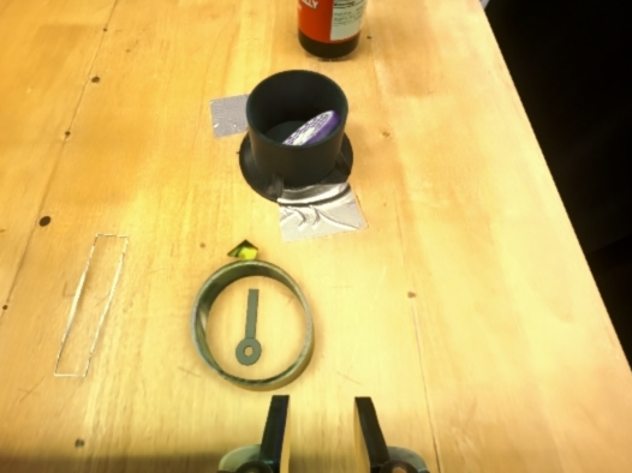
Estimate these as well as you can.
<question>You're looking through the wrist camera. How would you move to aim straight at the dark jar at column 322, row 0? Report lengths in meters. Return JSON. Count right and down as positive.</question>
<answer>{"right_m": 0.007, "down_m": -0.267}</answer>
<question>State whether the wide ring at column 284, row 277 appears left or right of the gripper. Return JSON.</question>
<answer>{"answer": "left"}</answer>
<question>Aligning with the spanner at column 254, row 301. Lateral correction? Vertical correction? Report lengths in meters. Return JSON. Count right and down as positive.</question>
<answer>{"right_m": -0.047, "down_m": -0.009}</answer>
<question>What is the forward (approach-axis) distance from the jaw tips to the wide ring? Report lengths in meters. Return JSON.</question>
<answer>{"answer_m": 0.114}</answer>
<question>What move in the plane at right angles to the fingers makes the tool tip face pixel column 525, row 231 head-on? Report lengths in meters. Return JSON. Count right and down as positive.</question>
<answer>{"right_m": 0.178, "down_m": -0.057}</answer>
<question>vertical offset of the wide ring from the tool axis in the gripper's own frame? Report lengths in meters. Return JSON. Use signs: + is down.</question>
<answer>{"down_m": -0.029}</answer>
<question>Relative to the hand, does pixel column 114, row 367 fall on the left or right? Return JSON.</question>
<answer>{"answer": "left"}</answer>
